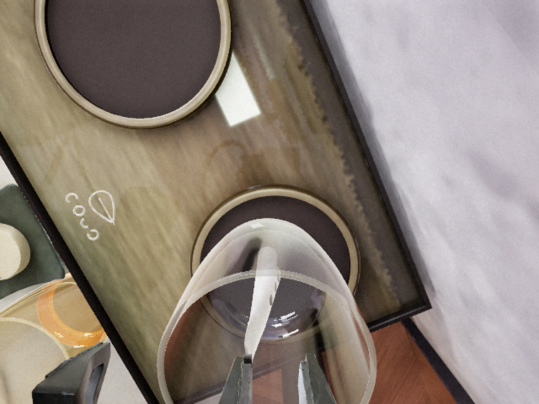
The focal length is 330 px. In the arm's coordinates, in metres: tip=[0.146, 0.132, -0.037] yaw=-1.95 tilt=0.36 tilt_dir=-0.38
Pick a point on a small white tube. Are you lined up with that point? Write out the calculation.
Small white tube: at (262, 301)
Where the gripper would land: (273, 286)
Gap right in the picture ≈ -0.005 m
Gap up in the picture ≈ 0.013 m (measured parallel to the ground, though from here the point appears below the landing spot)
Picture right, in the arm's axes = (cos(yaw), sin(yaw)) = (cos(-1.95), sin(-1.95)) = (-0.370, -0.929)
Picture up, in the arm's axes = (-sin(yaw), cos(yaw)) = (0.929, -0.370)
Move = gap right × picture right + gap up × picture up = -0.005 × (-0.370, -0.929) + 0.013 × (0.929, -0.370) = (0.014, 0.000) m
New position = tip + move = (0.146, 0.132) + (0.014, 0.000) = (0.160, 0.132) m
Length of the move = √(0.014² + 0.000²) = 0.014 m
Lined up (within 0.02 m)? 0.014 < 0.02, so yes
